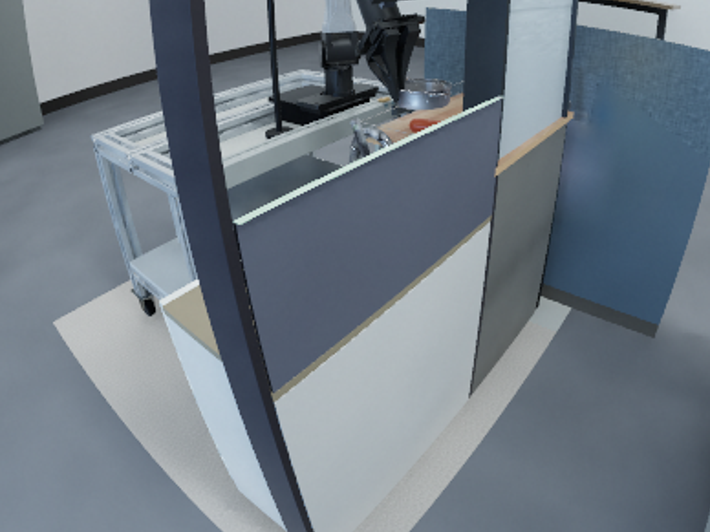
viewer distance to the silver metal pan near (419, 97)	27.0 in.
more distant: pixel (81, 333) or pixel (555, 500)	Pixel (81, 333).
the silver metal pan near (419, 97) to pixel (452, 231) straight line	8.2 in.
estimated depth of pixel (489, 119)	24.4 in.
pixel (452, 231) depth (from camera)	25.3 in.
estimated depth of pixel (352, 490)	27.1 in.
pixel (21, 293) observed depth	52.0 in.
